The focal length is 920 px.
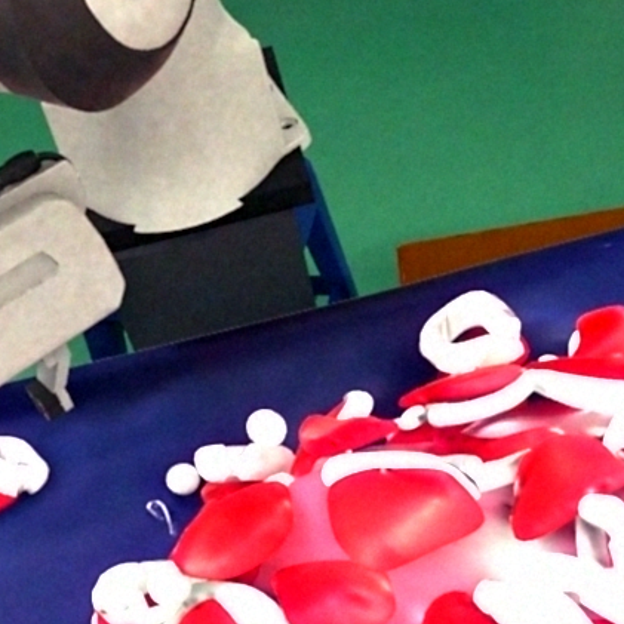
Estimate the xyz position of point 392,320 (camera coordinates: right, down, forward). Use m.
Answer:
(0.046, 0.006, 0.537)

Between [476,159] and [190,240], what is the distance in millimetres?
1304

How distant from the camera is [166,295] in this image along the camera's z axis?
658mm

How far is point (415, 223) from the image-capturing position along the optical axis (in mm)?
1735

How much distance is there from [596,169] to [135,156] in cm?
133.2

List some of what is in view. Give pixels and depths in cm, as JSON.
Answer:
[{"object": "little hat", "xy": [494, 325], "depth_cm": 48.5}]

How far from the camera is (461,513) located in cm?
35.1

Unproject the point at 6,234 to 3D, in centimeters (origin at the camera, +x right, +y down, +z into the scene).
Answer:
(-13.6, -3.4, 41.6)

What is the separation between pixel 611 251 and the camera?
0.55 metres

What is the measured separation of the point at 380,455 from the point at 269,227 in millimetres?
290

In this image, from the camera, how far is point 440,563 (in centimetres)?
36.3

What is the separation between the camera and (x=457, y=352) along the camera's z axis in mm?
470

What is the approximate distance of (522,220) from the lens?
1686 millimetres

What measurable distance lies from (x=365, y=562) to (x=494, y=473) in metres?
0.07

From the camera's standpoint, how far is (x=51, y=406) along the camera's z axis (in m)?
0.48
